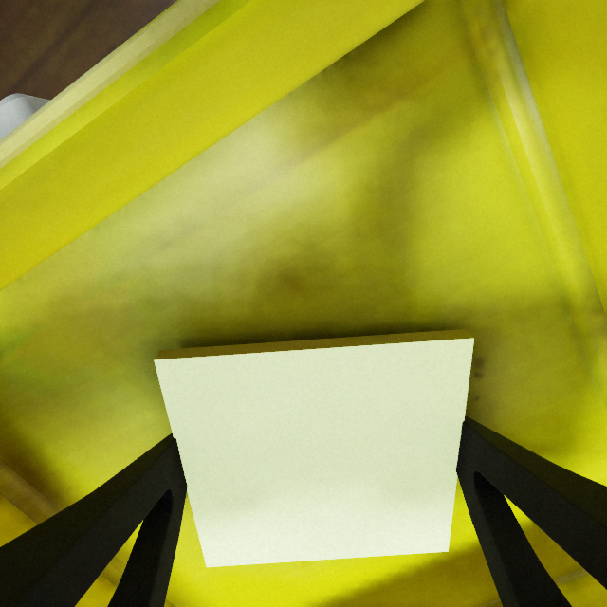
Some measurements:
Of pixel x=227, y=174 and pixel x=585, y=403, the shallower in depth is pixel x=227, y=174.
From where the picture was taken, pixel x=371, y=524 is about 12.0 centimetres away.
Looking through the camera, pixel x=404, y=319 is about 10.6 centimetres away.
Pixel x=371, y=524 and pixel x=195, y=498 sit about 5.3 centimetres from each other.
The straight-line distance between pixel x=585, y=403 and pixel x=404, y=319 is 6.3 centimetres.
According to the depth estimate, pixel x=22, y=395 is 11.4 centimetres from the camera.
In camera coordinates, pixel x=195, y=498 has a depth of 11.4 centimetres.
